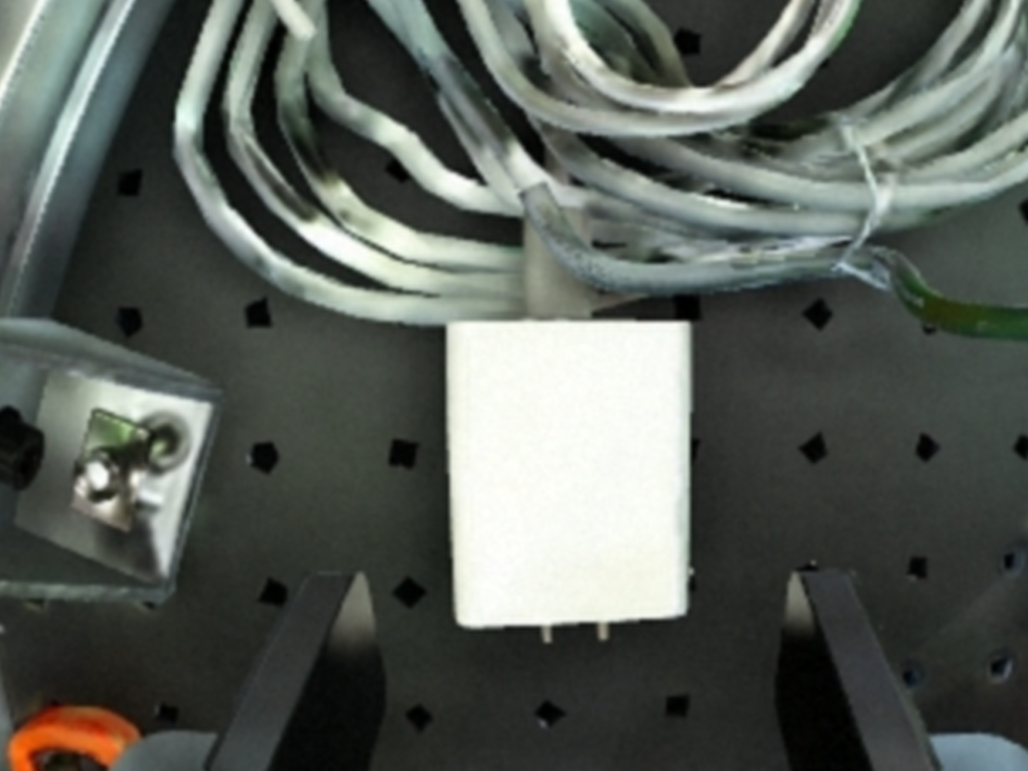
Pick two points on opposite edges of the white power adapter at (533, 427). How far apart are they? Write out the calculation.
Real size ≈ 3.7 cm
Opposite edges: (446, 427), (688, 427)
Size in pixels = 688 − 446 = 242 px
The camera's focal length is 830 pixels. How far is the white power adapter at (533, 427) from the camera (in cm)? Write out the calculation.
Distance from the camera = focal length × real size ÷ size in pixels = 830 × 3.7 ÷ 242 = 12.7 cm
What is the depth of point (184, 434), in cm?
12.9
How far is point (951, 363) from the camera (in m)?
0.156
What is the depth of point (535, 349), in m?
0.123
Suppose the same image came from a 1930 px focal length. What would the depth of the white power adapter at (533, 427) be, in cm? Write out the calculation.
Distance from the camera = focal length × real size ÷ size in pixels = 1930 × 3.7 ÷ 242 = 29.5 cm
